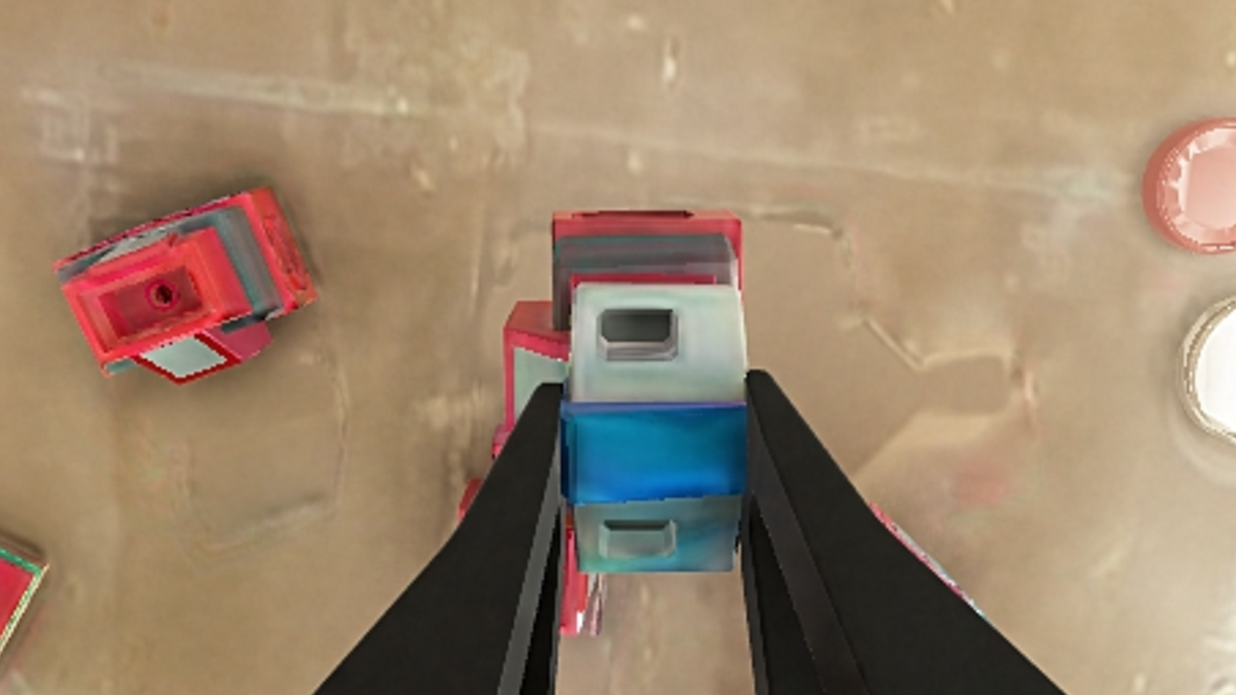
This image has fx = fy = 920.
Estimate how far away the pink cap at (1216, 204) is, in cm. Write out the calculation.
True span ~ 3.2 cm
Edges: (1216, 118), (1216, 254)
Span in pixels = 254 - 118 = 136 px
Distance = focal length * true span / span in pixels = 920 * 3.2 / 136 = 21.6 cm
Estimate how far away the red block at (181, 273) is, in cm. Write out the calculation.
True span ~ 3.6 cm
Edges: (159, 219), (222, 369)
Span in pixels = sqrt((222 - 159)**2 + (369 - 219)**2) = 163 px
Distance = focal length * true span / span in pixels = 920 * 3.6 / 163 = 20.3 cm
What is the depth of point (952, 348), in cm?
22.9
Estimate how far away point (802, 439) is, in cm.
9.6
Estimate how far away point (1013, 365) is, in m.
0.230
